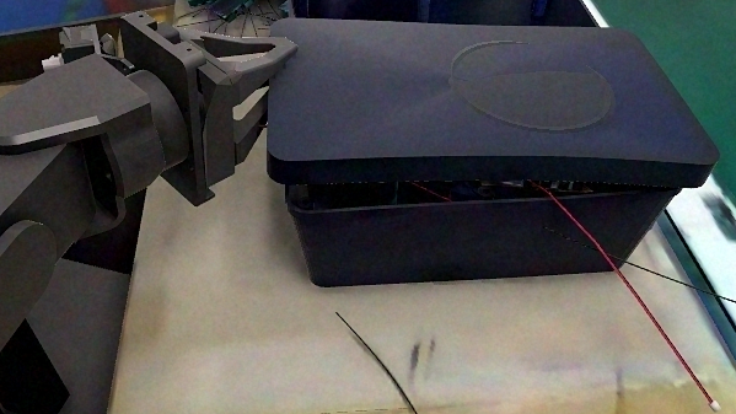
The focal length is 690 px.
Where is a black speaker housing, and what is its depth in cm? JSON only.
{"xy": [356, 75], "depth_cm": 42.2}
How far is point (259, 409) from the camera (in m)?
0.42
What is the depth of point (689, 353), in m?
0.42
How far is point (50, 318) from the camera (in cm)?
110.9
